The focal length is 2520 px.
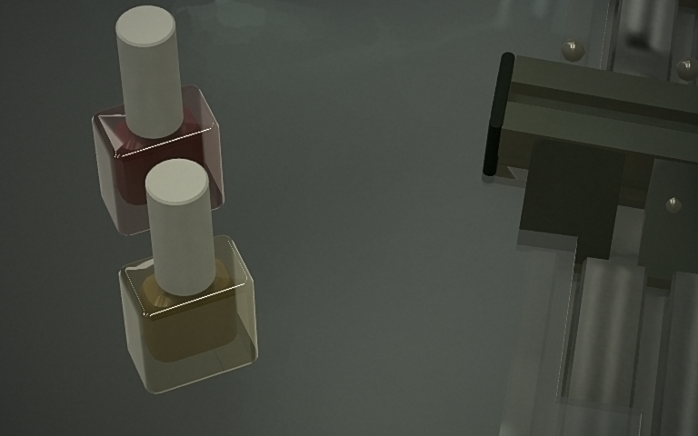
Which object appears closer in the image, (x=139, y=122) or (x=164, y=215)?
(x=164, y=215)

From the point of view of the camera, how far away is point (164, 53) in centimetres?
64.7

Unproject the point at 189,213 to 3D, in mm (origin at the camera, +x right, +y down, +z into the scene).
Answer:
(-39, -1, 608)

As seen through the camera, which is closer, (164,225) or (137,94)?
(164,225)

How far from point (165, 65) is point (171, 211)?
2.27 inches

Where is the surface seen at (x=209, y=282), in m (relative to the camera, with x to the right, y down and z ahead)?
(-0.035, 0.016, 0.632)

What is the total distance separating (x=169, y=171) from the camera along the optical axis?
0.612 meters

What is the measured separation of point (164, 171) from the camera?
612mm

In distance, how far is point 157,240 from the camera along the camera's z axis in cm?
61.8

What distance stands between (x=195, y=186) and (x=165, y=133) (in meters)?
0.062

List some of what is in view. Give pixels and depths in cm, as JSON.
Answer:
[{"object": "olive-brown nail polish", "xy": [184, 336], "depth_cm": 63.7}]

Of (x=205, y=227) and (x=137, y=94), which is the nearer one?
(x=205, y=227)

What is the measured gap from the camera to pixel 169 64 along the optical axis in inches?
25.63

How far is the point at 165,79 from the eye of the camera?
65.4 cm

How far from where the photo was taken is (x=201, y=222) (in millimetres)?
613

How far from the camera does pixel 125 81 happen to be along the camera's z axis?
65.6cm
